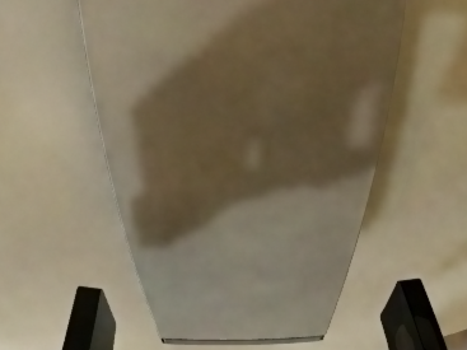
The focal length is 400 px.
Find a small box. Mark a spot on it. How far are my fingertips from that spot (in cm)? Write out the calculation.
Where the fingertips would meet: pixel (251, 277), depth: about 12.0 cm
Small box: pixel (229, 84), depth: about 9.5 cm
Ahead = object depth - fingertip depth = 9.5 - 12.0 = -2.5 cm
Right of the fingertips: about -0.8 cm
Down from the fingertips: about -5.8 cm
Straight-line distance = sqrt(ahead^2 + right^2 + down^2) = sqrt((-2.5)^2 + (-0.8)^2 + (-5.8)^2) = 6.4 cm
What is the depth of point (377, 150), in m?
0.105
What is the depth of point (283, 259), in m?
0.128
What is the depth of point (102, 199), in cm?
18.5
